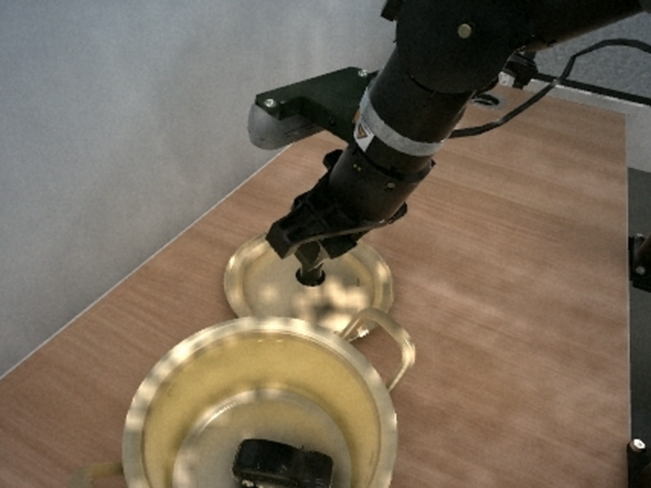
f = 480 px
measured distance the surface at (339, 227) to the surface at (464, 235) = 273 mm
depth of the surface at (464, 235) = 558 mm
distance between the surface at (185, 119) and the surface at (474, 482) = 392 mm
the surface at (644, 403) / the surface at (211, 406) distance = 1327 mm
